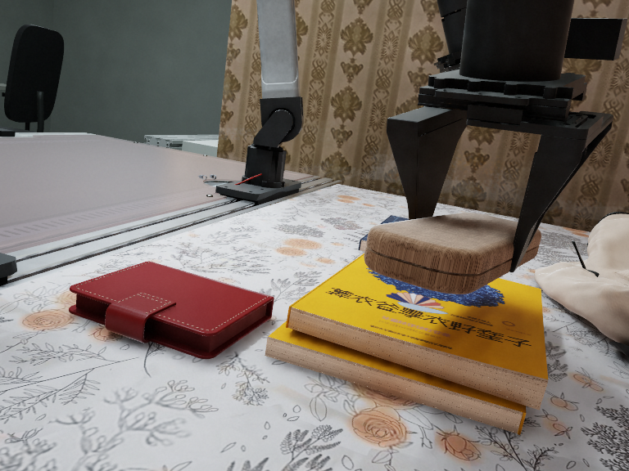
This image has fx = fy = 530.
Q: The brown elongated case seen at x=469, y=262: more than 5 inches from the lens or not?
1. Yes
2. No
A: 1.
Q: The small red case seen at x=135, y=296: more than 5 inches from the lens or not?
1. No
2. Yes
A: 2.
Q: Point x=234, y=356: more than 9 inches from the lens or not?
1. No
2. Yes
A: 2.
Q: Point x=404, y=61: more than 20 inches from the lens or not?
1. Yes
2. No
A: 1.
